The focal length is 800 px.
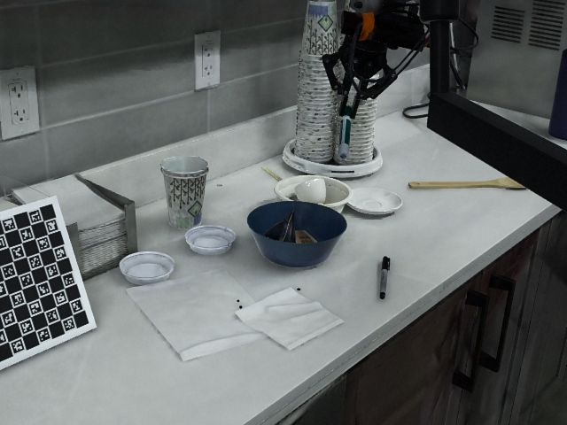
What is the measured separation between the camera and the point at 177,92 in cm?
160.7

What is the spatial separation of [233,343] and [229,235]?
332 mm

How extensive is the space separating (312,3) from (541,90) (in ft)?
2.966

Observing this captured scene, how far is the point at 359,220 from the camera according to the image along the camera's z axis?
62.54 inches

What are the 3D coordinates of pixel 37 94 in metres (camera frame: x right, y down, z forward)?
(-0.415, -0.200, 1.352)

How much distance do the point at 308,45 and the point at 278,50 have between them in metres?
0.120

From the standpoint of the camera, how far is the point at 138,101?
5.030ft

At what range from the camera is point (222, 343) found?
45.88 inches

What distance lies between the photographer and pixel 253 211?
1446mm

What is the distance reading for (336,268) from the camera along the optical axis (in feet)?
4.587

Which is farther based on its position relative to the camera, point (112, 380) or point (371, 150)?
point (371, 150)

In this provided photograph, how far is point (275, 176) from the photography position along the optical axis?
1771 mm

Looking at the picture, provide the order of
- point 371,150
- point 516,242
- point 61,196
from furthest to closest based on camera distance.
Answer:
point 371,150
point 516,242
point 61,196

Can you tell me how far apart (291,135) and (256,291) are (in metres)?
0.686

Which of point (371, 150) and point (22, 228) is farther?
point (371, 150)

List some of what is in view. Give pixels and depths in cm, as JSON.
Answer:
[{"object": "white paper napkin", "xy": [203, 302], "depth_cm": 127.0}, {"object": "small white shallow container", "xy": [149, 262], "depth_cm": 137.7}]

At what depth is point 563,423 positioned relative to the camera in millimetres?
2378

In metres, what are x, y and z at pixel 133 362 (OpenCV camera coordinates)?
(-0.210, 0.210, 1.117)
